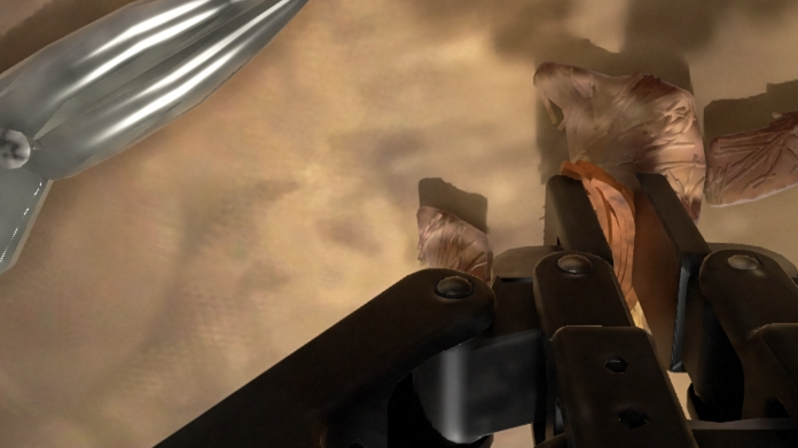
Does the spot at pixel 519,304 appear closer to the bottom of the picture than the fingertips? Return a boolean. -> True
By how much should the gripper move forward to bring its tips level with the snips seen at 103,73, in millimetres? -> 6mm
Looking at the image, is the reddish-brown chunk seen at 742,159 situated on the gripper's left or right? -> Right
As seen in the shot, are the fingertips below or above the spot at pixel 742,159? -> Below
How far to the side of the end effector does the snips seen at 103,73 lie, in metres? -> 0.099m to the left
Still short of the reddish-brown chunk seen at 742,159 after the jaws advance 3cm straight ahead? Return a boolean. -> False
